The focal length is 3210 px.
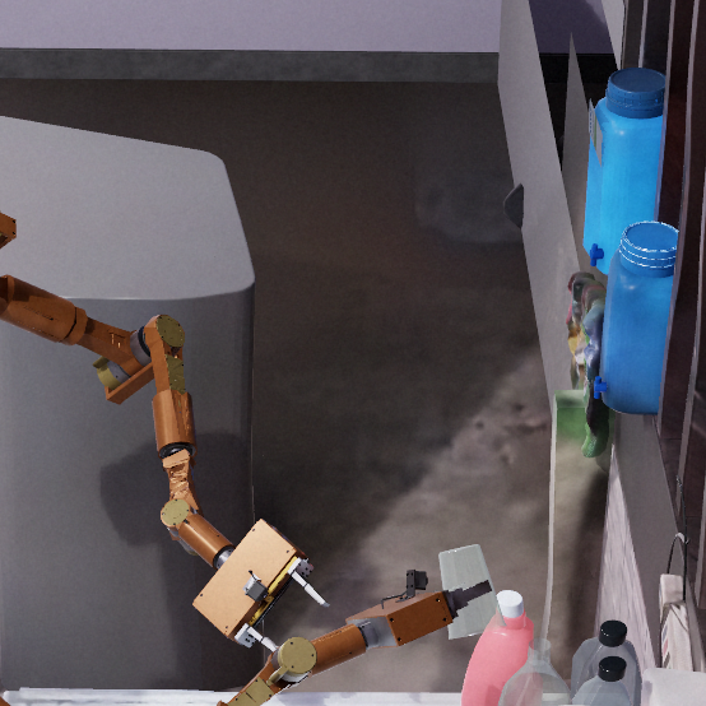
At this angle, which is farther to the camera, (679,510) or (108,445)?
(108,445)

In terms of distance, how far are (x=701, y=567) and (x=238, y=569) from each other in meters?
0.67

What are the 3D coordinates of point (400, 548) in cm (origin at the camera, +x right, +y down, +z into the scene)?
(9.3, 38.2, 625.4)

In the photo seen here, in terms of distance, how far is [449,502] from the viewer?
6398 millimetres

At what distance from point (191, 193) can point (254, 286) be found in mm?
341

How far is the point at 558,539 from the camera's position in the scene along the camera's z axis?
5.73 metres

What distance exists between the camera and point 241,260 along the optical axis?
5523 mm

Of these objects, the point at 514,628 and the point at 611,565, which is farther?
the point at 611,565

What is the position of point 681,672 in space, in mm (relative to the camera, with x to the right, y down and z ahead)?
(448, 436, 4377)

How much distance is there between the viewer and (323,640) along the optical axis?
4.14 metres

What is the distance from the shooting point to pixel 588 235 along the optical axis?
17.262 feet

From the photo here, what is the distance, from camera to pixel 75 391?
549.3 centimetres

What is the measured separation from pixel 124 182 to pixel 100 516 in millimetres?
609

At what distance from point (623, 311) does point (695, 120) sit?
386 mm

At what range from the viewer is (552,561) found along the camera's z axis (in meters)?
5.76

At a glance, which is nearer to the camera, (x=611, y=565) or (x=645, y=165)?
(x=645, y=165)

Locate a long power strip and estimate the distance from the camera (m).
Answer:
(676, 645), 4.644 m

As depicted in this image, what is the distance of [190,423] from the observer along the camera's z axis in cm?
471.1
